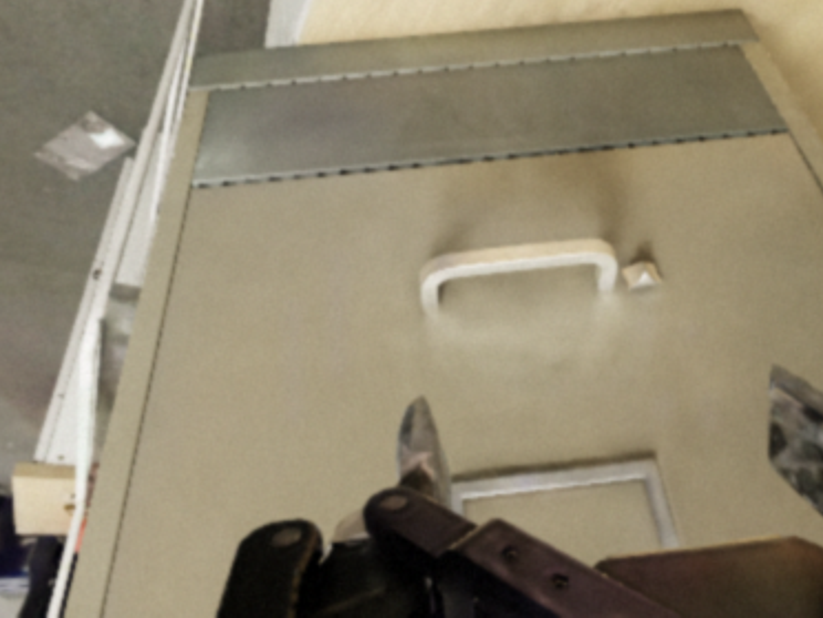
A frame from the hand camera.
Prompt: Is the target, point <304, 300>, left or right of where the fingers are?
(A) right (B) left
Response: (B) left

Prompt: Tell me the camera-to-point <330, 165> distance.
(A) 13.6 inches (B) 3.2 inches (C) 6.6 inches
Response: (A) 13.6 inches

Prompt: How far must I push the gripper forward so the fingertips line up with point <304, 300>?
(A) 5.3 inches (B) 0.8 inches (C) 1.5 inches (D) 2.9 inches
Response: (A) 5.3 inches

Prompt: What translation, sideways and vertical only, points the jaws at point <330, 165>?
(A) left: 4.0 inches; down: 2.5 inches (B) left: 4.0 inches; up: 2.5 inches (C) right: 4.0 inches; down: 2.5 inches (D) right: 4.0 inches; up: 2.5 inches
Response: (B) left: 4.0 inches; up: 2.5 inches

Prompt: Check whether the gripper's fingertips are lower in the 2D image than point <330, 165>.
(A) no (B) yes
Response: (B) yes

